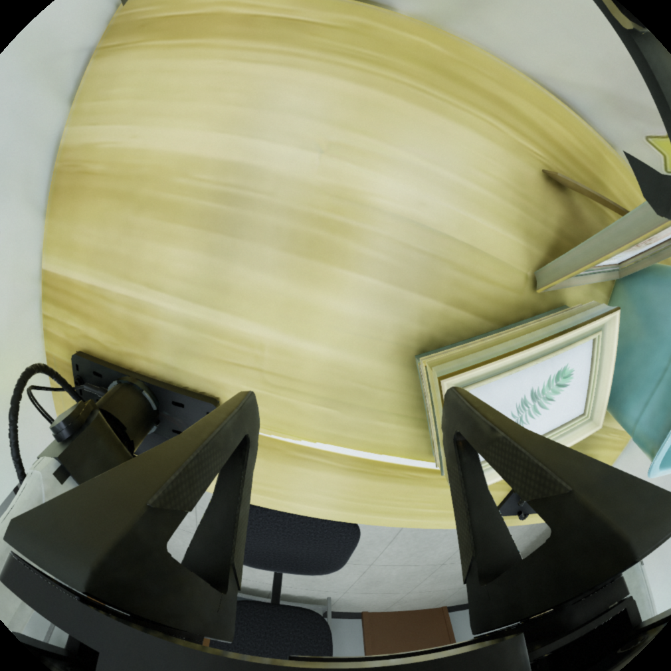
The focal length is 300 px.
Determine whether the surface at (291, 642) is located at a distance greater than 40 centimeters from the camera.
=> Yes
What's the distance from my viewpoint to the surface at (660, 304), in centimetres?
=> Roughly 18.1 centimeters.
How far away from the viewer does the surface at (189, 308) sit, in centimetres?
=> Maybe 26.1 centimeters.
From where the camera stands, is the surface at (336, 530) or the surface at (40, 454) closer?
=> The surface at (40, 454) is nearer the lens.
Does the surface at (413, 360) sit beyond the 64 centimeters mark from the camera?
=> No
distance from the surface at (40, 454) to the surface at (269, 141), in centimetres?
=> Around 32.3 centimeters.
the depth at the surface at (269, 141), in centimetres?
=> Its depth is about 21.2 centimeters.
